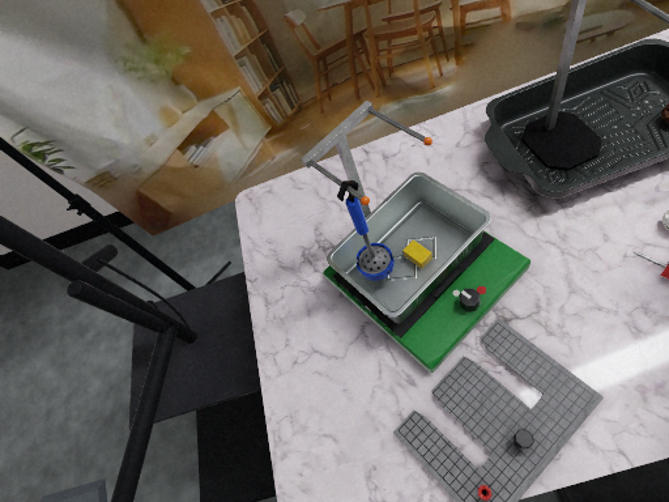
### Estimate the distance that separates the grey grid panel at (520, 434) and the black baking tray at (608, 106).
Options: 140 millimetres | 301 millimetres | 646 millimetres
646 millimetres

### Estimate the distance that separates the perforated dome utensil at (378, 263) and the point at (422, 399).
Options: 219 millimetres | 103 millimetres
219 millimetres

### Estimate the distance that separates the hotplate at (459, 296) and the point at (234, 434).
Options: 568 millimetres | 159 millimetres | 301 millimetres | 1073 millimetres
1073 millimetres

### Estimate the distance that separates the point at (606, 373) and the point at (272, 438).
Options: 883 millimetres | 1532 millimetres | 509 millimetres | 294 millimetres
509 millimetres

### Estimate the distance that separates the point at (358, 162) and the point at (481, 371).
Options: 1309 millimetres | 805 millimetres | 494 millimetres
494 millimetres

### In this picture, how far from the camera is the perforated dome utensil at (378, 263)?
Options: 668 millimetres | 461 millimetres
668 millimetres

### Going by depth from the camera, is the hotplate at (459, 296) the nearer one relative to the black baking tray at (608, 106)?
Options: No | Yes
Yes

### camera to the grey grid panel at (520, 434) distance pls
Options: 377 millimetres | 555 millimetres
555 millimetres

